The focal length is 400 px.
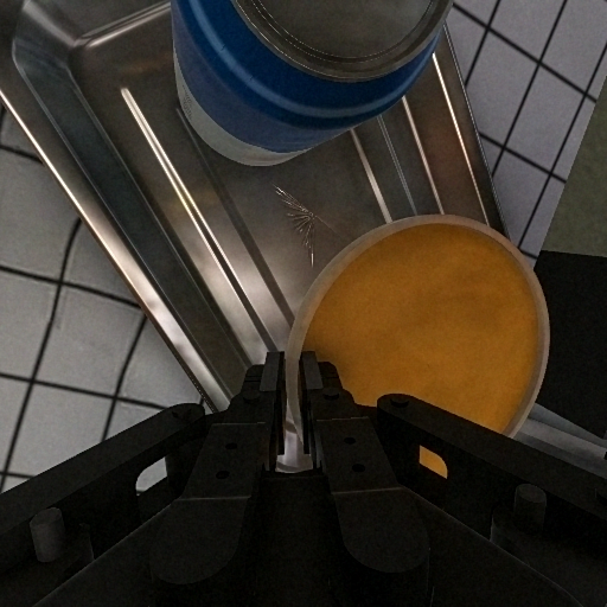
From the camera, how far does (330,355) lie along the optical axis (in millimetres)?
153

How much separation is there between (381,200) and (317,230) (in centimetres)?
3.8

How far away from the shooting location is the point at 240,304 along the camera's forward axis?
0.667ft

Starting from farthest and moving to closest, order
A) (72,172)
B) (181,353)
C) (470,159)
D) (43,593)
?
(470,159) → (181,353) → (72,172) → (43,593)

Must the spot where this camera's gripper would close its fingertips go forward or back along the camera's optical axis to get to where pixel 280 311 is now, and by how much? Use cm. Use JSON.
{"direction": "forward", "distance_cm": 5.7}

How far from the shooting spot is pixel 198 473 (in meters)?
0.074

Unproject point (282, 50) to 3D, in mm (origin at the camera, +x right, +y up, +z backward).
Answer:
(-4, 50, -79)

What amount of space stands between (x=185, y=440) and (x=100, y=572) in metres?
0.040

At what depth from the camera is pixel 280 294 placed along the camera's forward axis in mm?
208

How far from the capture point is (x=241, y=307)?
0.669 ft

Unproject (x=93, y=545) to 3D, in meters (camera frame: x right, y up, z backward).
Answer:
(-0.044, -0.050, -0.083)

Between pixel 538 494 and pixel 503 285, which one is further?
pixel 503 285

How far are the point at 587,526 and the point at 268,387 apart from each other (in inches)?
3.20

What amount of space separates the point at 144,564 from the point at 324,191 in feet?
0.573

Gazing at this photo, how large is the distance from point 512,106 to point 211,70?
0.198m

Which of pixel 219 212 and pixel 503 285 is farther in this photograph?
pixel 219 212

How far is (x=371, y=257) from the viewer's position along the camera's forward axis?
148 millimetres

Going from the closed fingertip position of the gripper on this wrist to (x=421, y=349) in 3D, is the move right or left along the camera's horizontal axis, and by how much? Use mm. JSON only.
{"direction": "right", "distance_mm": 51}

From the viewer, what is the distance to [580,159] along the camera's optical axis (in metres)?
1.119

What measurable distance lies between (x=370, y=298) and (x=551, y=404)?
295 millimetres

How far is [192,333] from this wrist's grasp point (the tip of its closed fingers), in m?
0.061

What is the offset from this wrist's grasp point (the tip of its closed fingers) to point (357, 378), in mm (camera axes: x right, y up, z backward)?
(25, 0, -4)

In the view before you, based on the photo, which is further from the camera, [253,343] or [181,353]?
[253,343]

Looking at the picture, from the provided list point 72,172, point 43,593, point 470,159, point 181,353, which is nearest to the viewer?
point 43,593

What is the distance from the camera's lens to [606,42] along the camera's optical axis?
231mm

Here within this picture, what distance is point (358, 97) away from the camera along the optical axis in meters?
0.094

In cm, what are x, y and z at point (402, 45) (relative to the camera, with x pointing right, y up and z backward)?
(2.2, 5.7, -8.8)
